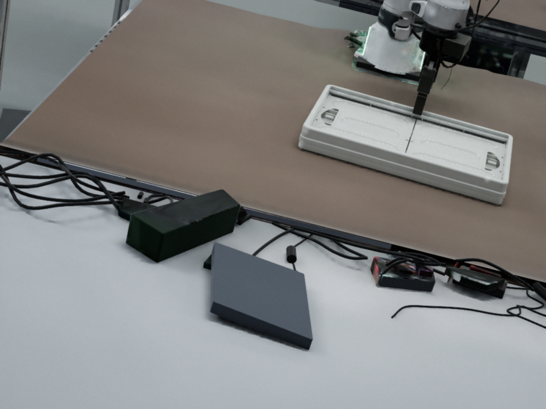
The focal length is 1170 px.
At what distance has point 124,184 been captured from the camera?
2058 mm

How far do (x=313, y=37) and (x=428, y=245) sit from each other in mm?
1095

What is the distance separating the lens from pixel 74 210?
193.2 cm

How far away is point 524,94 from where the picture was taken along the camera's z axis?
2.99 metres

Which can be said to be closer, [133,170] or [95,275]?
[95,275]

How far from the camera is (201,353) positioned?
1.64m

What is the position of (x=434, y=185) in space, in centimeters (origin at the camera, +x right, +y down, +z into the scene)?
(32.1, -3.9, 232.5)

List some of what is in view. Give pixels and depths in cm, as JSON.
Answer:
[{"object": "white storage box", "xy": [480, 173], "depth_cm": 236.9}, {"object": "big adapter", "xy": [196, 220], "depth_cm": 187.4}, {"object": "blue-grey square slab", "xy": [266, 309], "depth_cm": 173.3}]

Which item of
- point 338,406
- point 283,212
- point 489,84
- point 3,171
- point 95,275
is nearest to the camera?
point 338,406

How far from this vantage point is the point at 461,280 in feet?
6.39

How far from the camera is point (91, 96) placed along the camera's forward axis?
7.815 ft

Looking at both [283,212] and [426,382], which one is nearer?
[426,382]

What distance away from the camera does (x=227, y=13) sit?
10.074 feet

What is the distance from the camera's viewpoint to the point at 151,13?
2942 millimetres

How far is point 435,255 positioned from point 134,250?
54.9 centimetres

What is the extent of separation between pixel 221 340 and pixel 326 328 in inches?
6.95

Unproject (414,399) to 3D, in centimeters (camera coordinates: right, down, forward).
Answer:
(19.9, 27.4, 164.7)

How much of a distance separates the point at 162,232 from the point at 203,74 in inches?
34.72
